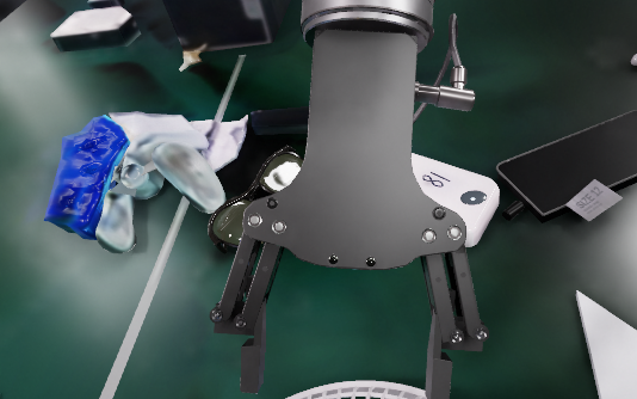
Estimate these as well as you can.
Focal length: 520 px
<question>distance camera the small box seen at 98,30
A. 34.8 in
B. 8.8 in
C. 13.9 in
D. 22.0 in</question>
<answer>A</answer>
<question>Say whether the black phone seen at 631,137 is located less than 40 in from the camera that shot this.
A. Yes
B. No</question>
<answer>A</answer>
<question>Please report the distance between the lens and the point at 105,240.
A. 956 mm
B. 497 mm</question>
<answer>B</answer>
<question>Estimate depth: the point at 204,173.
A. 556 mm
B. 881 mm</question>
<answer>A</answer>
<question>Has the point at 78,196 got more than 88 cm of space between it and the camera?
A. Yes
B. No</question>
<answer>B</answer>
